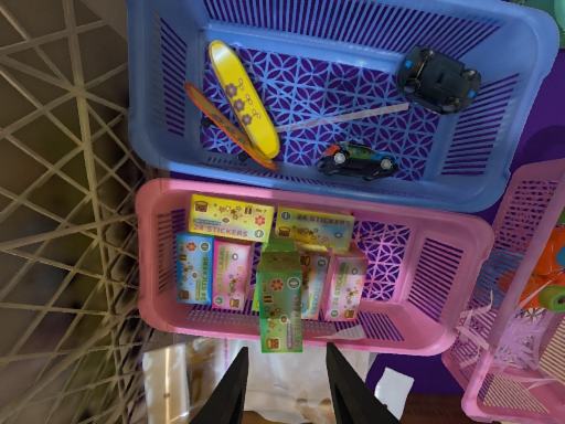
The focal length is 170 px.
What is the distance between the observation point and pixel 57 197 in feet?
0.313

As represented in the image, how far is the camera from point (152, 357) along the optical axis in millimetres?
143

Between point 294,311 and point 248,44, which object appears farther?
point 248,44

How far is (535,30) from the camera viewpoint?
10.7 centimetres

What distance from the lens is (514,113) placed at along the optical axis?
0.385 feet

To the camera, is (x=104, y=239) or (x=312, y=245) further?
(x=312, y=245)

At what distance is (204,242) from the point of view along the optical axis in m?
0.141

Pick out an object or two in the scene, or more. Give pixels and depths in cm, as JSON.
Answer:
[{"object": "toy car", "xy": [338, 159], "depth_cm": 13.3}, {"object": "pink sticker box", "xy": [224, 274], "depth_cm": 14.7}, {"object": "beige lattice crate", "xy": [114, 12], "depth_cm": 10.5}, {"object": "blue basket", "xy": [537, 39], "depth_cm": 10.8}, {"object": "pink basket", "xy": [469, 232], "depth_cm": 13.3}, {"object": "green sticker box", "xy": [276, 330], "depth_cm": 12.0}]

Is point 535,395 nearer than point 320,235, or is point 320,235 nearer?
point 320,235

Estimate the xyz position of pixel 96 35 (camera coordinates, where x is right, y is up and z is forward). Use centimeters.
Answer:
(-12.0, 11.4, 10.8)

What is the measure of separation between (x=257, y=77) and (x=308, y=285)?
18.9 centimetres

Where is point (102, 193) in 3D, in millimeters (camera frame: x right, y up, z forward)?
(-128, 13, 119)

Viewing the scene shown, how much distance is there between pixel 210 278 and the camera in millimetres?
148

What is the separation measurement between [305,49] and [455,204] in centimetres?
17.6

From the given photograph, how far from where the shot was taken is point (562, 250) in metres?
0.167

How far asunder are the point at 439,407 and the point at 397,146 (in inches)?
12.51

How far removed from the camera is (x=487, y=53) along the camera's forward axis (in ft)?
0.422

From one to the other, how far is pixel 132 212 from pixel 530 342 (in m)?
0.461
